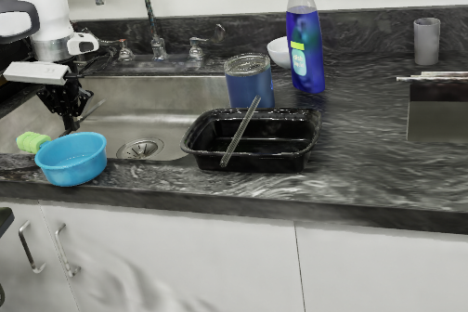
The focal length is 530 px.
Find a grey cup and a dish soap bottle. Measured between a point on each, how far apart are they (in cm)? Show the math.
Grey cup: pixel (427, 30), depth ≈ 110.5 cm
Dish soap bottle: pixel (301, 5), depth ≈ 101.5 cm
Offset across the image ≈ 27.5 cm
Depth offset = 110.5 - 101.5 = 9.0 cm
Straight-line distance = sqrt(offset across the image^2 + depth offset^2) = sqrt(27.5^2 + 9.0^2) = 28.9 cm
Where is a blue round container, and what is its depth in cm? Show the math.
Location: (75, 161)
Opposite edges: (34, 159), (106, 159)
Span in the image = 106 - 34 = 72 px
Real span ≈ 11.6 cm
Distance from the camera = focal length * real span / span in the image = 530 * 11.6 / 72 = 85.4 cm
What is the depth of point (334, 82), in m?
1.128
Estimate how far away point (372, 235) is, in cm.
77.0
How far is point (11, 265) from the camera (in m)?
1.048
